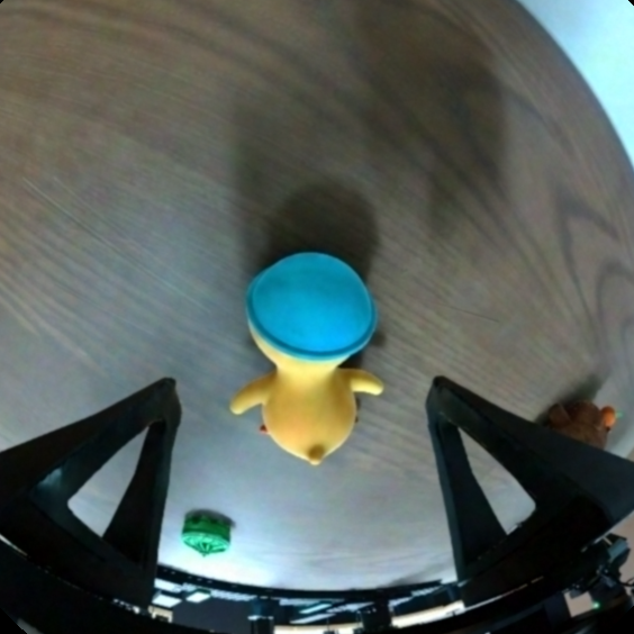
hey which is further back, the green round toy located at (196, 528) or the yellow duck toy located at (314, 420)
the green round toy
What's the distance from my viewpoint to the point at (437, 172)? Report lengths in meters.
0.130m
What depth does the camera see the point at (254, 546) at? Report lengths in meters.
0.275m
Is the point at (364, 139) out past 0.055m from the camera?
yes
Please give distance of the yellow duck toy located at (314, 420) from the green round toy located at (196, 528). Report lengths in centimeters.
21.5cm
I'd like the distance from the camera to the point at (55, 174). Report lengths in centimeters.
10.5cm
